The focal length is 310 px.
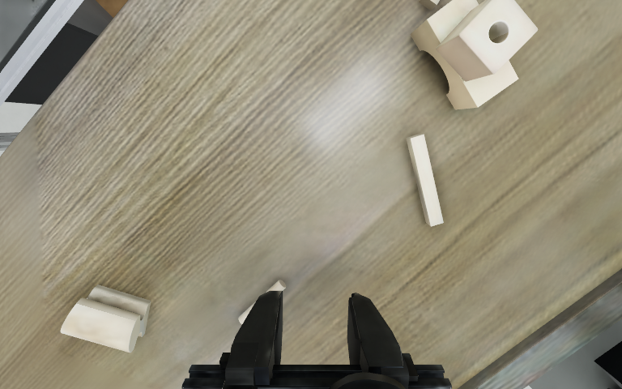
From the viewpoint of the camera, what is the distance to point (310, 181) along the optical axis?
0.233m

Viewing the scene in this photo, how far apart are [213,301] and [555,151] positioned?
292 mm

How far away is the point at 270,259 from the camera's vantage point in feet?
0.808

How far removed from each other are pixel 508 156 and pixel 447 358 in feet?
0.590

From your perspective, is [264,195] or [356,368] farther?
[264,195]

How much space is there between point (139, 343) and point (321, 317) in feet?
0.516

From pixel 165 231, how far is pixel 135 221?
0.078 feet

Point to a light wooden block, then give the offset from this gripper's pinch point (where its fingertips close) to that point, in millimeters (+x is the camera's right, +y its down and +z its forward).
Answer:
(117, 309), offset (-149, 27, 72)

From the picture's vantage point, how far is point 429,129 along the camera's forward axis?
0.225m

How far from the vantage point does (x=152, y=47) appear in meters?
0.210

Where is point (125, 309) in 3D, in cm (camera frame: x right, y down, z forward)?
(-14.9, 9.2, 24.4)

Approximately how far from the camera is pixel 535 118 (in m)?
0.224

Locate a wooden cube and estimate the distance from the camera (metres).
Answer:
[472, 40], 0.156 metres

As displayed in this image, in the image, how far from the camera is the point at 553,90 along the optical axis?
8.67 inches

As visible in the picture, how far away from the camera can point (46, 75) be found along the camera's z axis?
0.486 m

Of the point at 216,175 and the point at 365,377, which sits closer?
the point at 365,377

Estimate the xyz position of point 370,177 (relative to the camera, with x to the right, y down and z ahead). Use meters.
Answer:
(0.045, -0.013, 0.232)

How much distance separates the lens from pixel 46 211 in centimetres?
23.5

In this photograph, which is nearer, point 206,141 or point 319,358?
point 206,141
